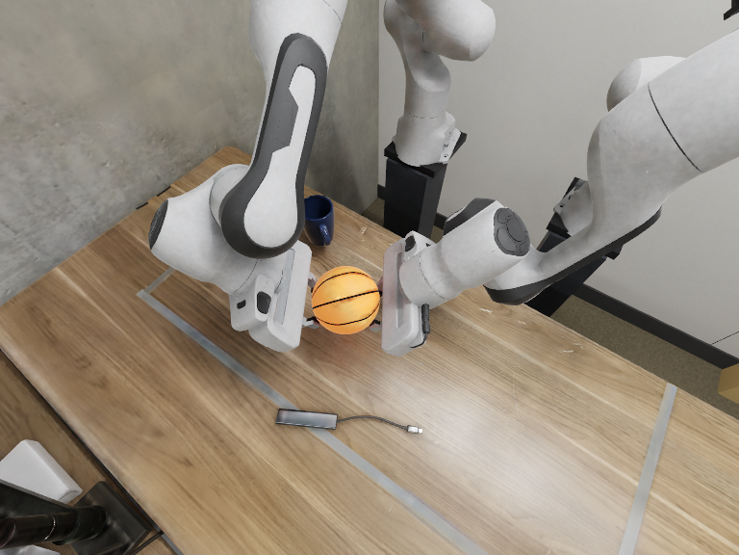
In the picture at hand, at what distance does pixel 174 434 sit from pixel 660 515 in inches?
33.47

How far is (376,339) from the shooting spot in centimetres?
74.9

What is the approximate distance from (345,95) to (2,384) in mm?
1375

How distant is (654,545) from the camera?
562 mm

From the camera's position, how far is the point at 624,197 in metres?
0.387

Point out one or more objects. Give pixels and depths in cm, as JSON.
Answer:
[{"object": "grey usb adapter", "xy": [331, 424], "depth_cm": 64.8}, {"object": "dark blue cup", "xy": [316, 226], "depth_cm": 80.2}, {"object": "orange ball", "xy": [354, 303], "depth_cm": 56.8}]

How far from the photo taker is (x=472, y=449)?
0.636 metres

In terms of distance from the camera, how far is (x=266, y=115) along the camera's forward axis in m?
0.392

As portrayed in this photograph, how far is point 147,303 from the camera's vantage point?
797 millimetres

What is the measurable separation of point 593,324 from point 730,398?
0.584m

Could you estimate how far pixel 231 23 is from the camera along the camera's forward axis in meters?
0.918

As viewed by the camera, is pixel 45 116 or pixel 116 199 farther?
pixel 116 199

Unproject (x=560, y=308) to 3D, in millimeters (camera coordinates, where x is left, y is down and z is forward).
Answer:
(-951, 156, 1757)

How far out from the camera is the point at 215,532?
1.880 ft

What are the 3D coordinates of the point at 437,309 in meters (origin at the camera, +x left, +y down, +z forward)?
(-0.151, 0.072, 0.786)

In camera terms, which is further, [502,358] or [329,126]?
[329,126]

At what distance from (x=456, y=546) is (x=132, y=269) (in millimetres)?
884

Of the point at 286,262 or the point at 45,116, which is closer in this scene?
the point at 286,262
